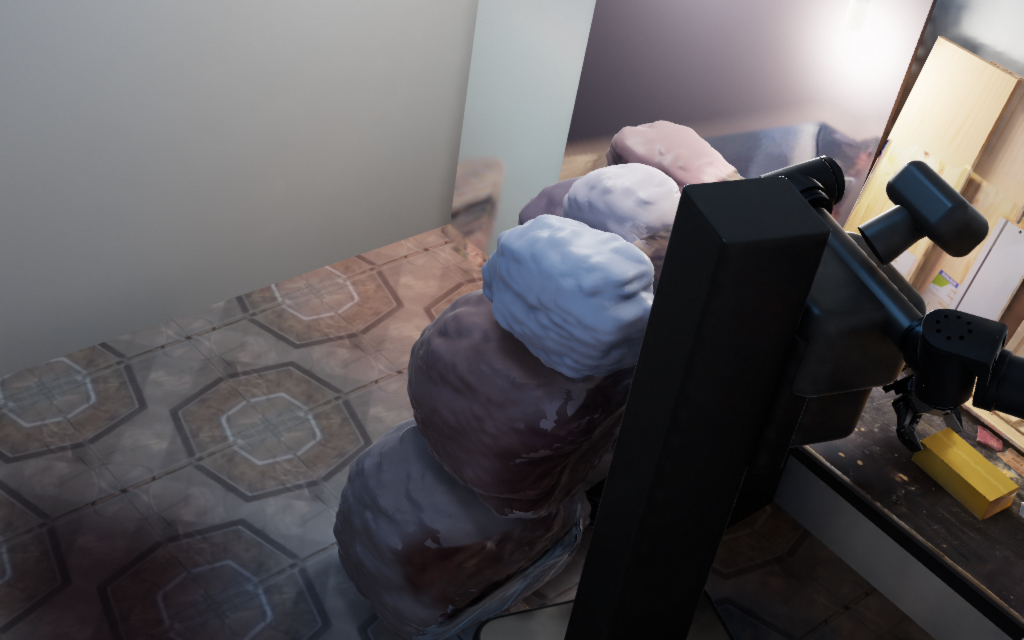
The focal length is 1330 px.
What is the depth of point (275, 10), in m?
3.437
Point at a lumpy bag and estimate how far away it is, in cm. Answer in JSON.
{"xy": [600, 320], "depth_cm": 242.3}
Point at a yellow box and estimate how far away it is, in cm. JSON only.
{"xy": [978, 481], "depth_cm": 244.4}
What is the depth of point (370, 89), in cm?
381.1
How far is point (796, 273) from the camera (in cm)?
193.8
